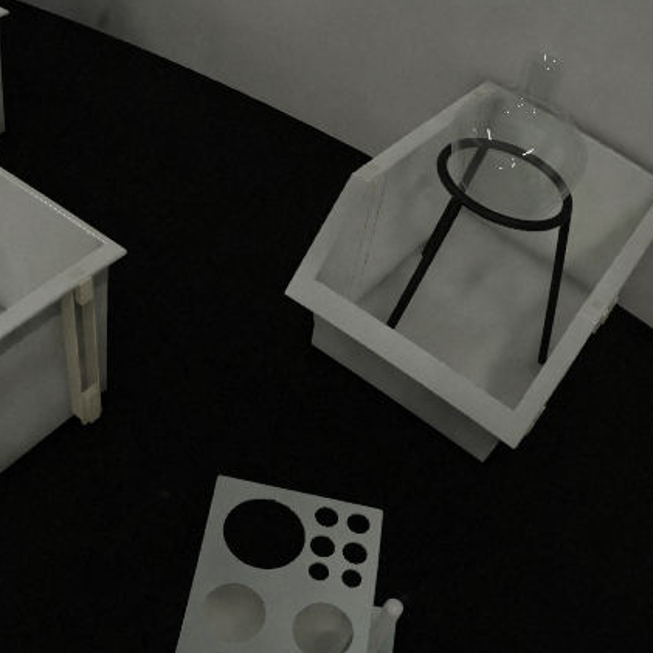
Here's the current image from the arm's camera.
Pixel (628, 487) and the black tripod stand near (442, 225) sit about 0.198 meters from each other.
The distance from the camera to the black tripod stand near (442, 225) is 0.434 meters.
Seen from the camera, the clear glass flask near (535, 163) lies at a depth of 0.394 meters.
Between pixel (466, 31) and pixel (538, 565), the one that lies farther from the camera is pixel (466, 31).
